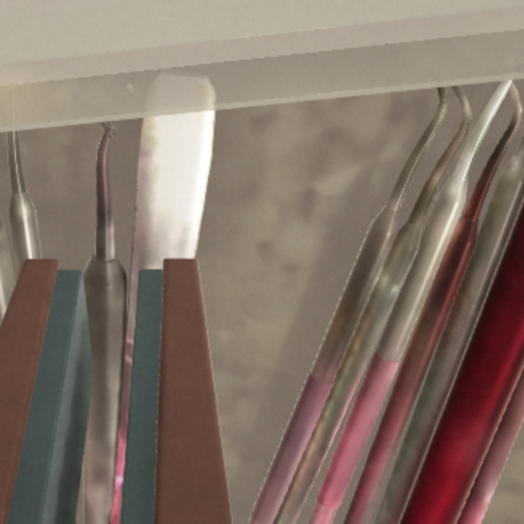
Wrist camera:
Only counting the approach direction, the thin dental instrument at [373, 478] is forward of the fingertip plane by 0.013 m.
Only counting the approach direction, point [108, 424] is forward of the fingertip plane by 0.015 m.
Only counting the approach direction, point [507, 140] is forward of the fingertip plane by 0.028 m.
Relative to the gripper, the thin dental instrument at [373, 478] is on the right.
